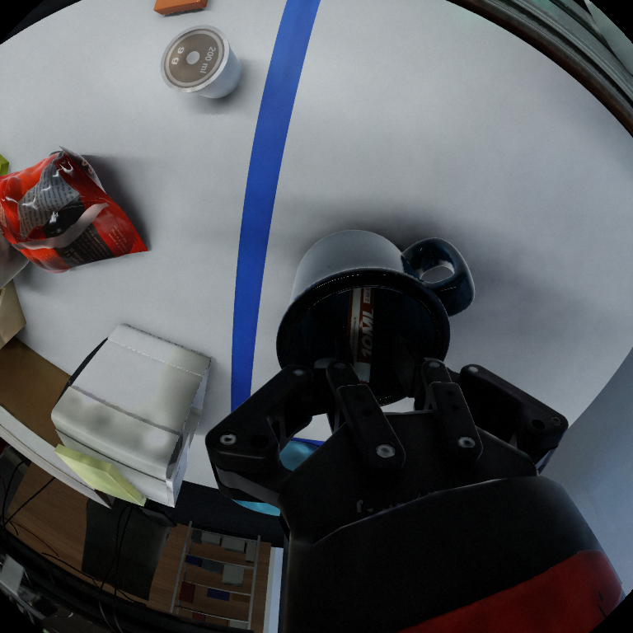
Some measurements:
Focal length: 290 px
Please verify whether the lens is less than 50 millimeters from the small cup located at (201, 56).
no
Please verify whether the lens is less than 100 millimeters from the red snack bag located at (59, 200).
no
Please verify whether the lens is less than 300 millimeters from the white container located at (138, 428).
yes
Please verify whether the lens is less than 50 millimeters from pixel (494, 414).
no
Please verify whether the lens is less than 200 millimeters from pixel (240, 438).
yes
